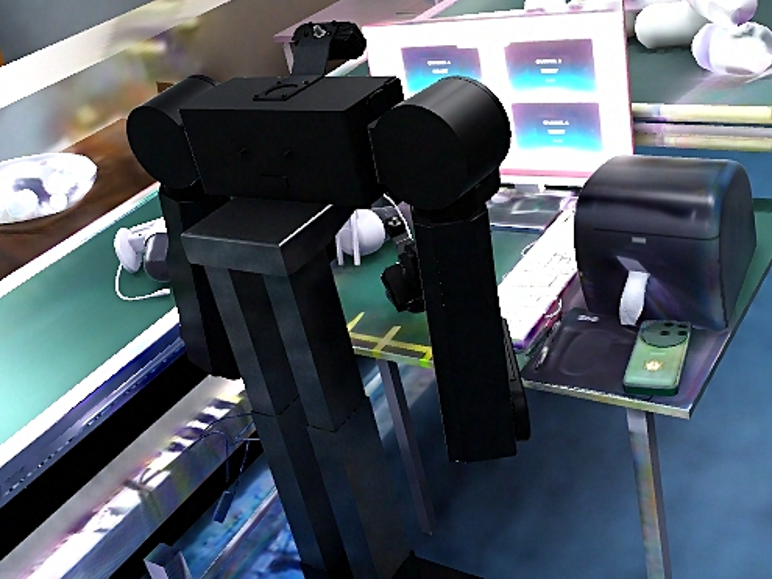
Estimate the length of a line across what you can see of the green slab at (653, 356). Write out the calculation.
True span: about 7.8 cm
Endpoints: (631, 351), (684, 363)
Apparent span = sqrt((684 - 631)^2 + (363 - 351)^2) = 54 px
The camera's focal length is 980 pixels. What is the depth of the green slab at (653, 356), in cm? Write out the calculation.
Distance from the camera = focal length * true span / apparent span = 980 * 7.8 / 54 = 141.6 cm
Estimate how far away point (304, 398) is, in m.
1.185
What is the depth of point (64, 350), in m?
1.593
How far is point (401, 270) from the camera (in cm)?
153.2
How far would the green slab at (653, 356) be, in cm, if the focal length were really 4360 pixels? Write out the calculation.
Distance from the camera = focal length * true span / apparent span = 4360 * 7.8 / 54 = 629.8 cm
